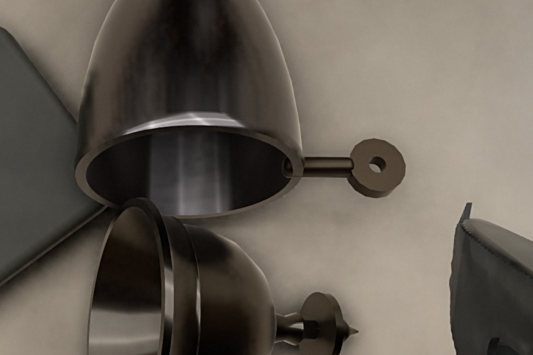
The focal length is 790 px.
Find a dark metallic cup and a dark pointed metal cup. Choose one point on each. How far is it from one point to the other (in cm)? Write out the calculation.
Dark metallic cup: at (176, 318), depth ≈ 15.1 cm
Dark pointed metal cup: at (227, 87), depth ≈ 15.5 cm
Gap across the image ≈ 4.5 cm
Depth gap = 15.5 - 15.1 = 0.4 cm
Distance = √(gap across the image² + depth gap²) = √(4.5² + 0.4²) = 4.5 cm
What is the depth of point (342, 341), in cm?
18.4
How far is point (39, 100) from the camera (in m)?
0.187
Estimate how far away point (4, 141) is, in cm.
18.5
